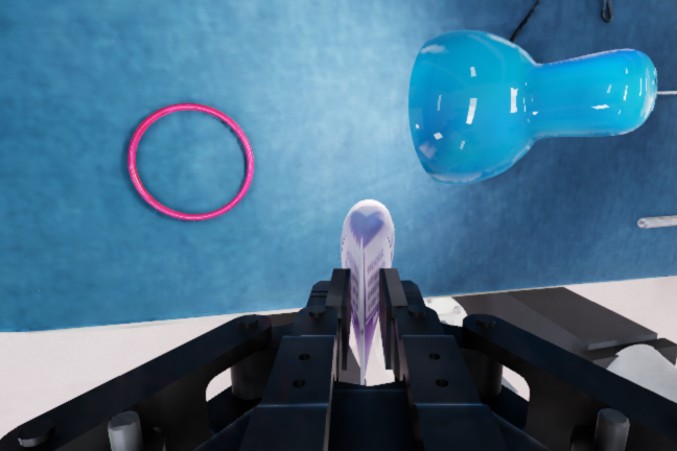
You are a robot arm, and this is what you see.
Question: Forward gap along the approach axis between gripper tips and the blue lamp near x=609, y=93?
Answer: Around 83 mm

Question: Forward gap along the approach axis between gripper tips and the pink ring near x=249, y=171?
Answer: Around 284 mm

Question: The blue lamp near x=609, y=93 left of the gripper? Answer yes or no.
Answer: No

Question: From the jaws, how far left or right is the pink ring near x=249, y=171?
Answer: Left 119 mm

